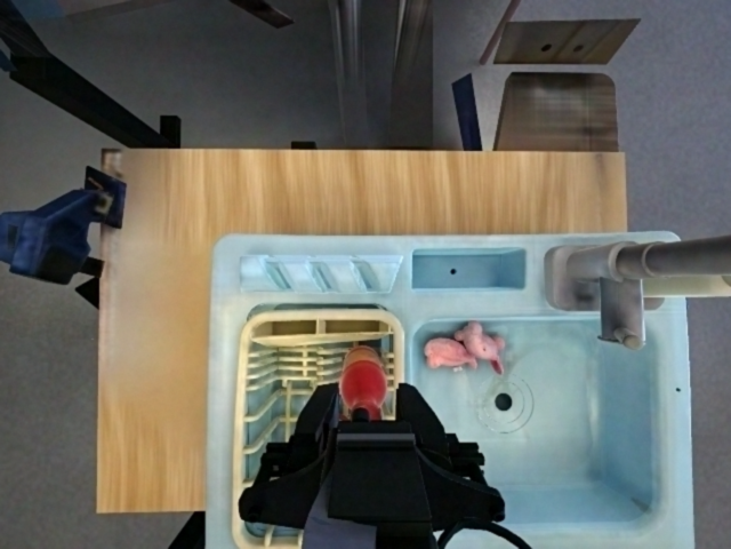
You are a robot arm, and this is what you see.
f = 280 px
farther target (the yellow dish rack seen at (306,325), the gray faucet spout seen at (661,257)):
yellow dish rack
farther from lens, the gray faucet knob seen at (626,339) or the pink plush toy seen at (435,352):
pink plush toy
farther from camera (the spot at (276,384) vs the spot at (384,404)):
spot at (276,384)
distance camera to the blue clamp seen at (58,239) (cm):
24.7
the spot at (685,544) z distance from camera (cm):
22.5
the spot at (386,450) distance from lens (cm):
8.2
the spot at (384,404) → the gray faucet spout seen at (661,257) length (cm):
20.8
